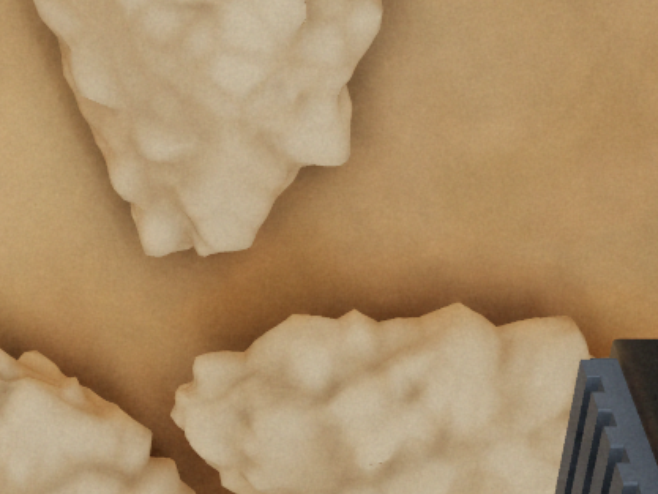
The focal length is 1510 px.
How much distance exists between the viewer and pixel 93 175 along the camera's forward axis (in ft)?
0.904

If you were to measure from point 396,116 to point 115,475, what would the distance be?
0.082 m

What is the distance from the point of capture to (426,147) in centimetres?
27.6

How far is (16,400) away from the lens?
26.4cm

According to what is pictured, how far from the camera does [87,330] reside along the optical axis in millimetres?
288

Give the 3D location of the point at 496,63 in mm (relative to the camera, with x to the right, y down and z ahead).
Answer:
(29, -32, 270)

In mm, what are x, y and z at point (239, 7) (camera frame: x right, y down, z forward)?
(-14, -36, 230)

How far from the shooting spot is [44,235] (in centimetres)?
28.0

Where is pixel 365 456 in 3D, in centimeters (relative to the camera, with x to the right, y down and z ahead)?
(0.6, 3.6, 26.1)

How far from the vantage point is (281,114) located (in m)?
0.245

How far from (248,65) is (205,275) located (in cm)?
6.1

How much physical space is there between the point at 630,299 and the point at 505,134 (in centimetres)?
3.9

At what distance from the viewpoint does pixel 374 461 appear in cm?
26.1

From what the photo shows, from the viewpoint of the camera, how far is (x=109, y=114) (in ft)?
0.809

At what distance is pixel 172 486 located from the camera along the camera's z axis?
0.278 metres
